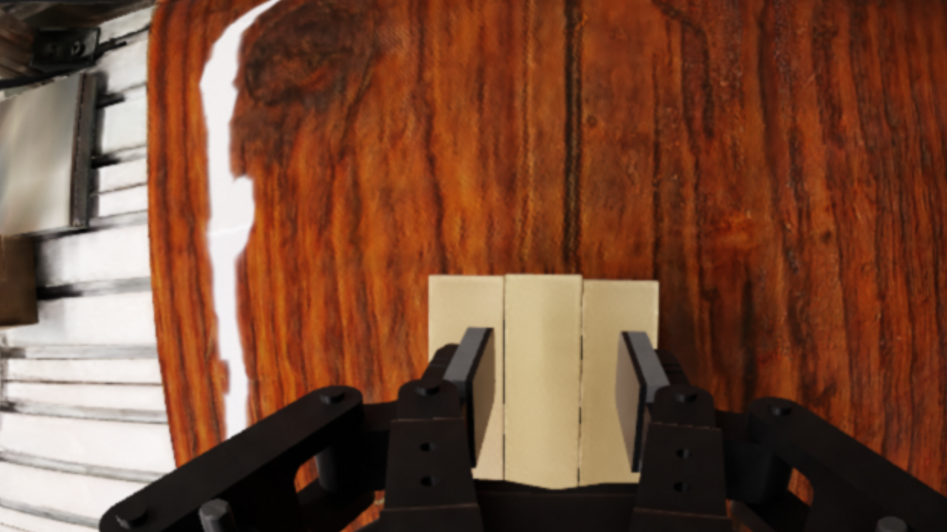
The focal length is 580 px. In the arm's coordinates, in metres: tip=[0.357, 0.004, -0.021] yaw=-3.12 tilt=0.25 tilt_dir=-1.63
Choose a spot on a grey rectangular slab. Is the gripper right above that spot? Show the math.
Grey rectangular slab: pixel (32, 148)
Spot straight below the gripper: (553, 354)
Offset right in the picture ≈ -0.341 m
Offset up in the picture ≈ 0.102 m
Picture right, in the arm's axes = (cos(yaw), sin(yaw)) = (cos(-3.12), sin(-3.12)) = (-1.000, -0.022)
Picture up, in the arm's axes = (-sin(yaw), cos(yaw)) = (0.022, -1.000)
Move = offset right × picture right + offset up × picture up = -0.341 × (-1.000, -0.022) + 0.102 × (0.022, -1.000) = (0.343, -0.094) m
Target = tip + move = (0.357, 0.004) + (0.343, -0.094) = (0.700, -0.090) m
Length of the move = √(0.343² + (-0.094)²) = 0.356 m
Lined up (within 0.02 m)? 0.356 ≥ 0.02, so no
